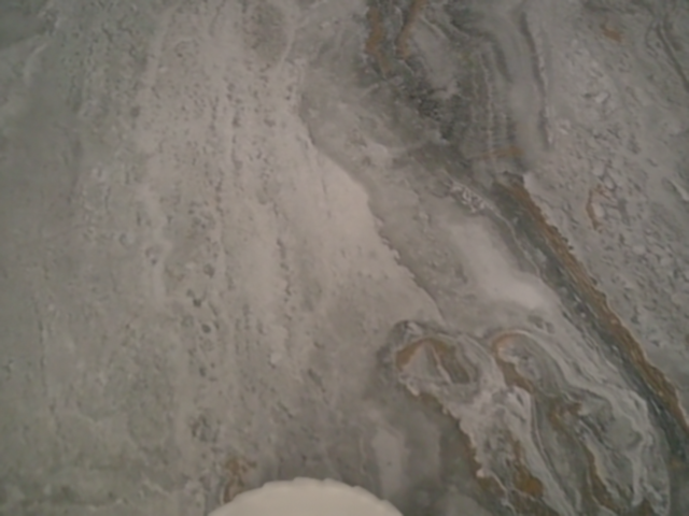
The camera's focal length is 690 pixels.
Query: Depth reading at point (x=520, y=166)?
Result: 217 mm
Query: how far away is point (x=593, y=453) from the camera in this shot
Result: 179 mm
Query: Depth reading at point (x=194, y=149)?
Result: 214 mm
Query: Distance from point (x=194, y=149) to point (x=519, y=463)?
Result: 132 mm
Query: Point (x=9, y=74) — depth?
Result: 223 mm
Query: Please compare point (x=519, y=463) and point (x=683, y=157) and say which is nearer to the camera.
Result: point (x=519, y=463)
